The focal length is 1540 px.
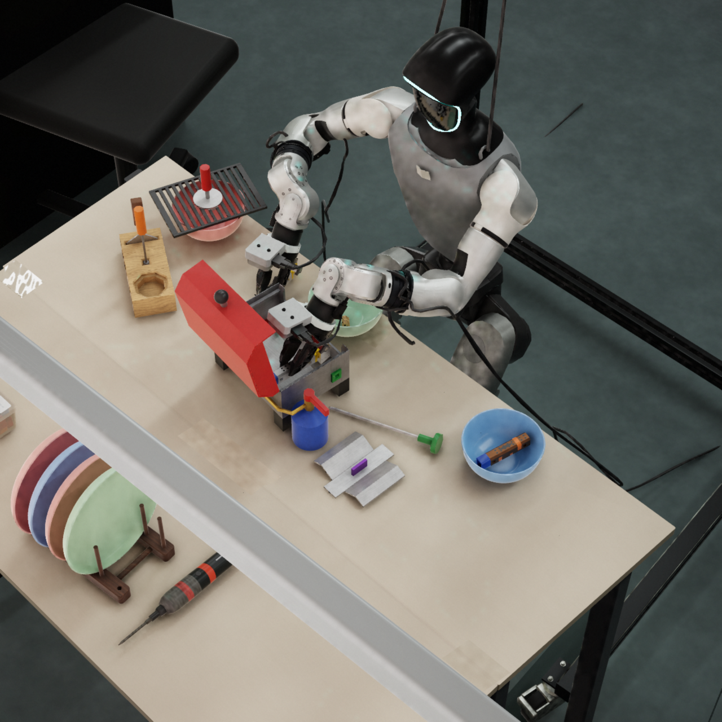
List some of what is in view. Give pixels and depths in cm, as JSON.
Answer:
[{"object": "grate", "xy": [193, 221], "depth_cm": 267.2}, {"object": "tool block", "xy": [154, 283], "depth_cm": 262.9}, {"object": "red-handled utensil", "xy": [205, 201], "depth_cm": 269.9}, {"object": "angular metal plate assembly", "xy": [357, 462], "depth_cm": 241.4}, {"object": "dark brown plate rack", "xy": [122, 592], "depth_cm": 224.0}, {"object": "barbecue", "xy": [208, 307], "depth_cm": 231.1}]

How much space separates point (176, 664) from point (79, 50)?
1815 millimetres

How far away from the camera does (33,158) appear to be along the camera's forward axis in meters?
3.70

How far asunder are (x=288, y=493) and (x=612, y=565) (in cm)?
50.5

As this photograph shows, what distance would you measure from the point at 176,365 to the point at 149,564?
38.7 centimetres

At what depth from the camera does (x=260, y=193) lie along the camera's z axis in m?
3.92

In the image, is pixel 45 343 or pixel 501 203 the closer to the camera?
pixel 501 203

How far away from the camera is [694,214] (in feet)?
12.72

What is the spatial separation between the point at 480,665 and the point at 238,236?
0.94m

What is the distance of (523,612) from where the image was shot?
2246 mm

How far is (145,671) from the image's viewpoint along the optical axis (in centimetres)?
218.1

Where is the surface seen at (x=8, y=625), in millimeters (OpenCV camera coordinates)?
(-712, 536, 3108)

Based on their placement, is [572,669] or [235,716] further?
[572,669]

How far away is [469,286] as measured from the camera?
2.41 m

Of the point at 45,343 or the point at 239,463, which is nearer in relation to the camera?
the point at 239,463

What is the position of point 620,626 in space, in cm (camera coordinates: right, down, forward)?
(50.0, 51.2, 296.6)

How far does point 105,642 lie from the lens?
2210 mm

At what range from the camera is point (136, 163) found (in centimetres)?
337.2
